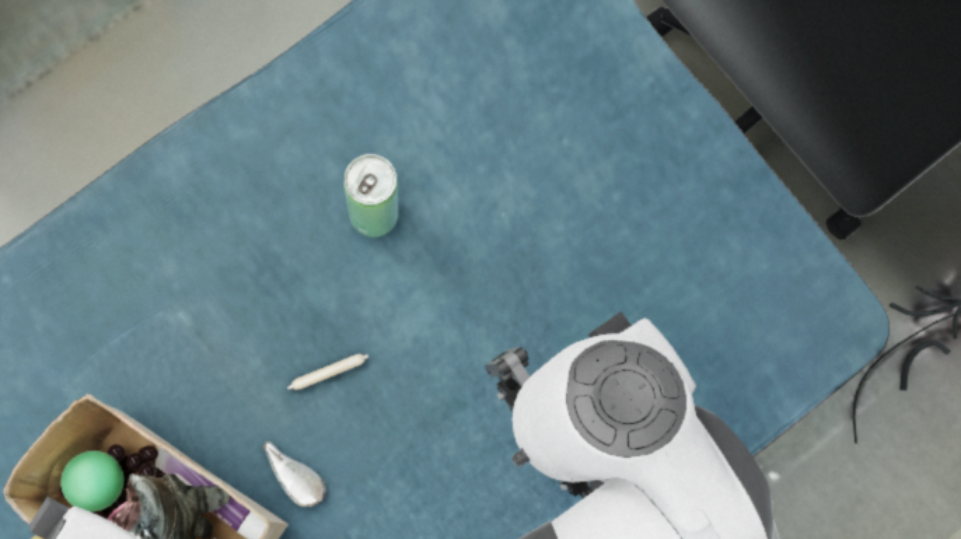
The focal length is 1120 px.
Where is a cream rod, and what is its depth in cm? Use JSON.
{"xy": [348, 364], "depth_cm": 127.7}
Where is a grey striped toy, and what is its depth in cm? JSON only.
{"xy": [171, 508], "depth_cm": 114.9}
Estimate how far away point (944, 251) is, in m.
2.116
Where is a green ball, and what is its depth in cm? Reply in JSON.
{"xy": [95, 475], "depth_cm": 116.0}
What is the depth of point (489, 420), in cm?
128.2
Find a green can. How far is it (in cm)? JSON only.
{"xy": [381, 213], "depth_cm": 121.5}
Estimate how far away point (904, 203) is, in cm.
213.1
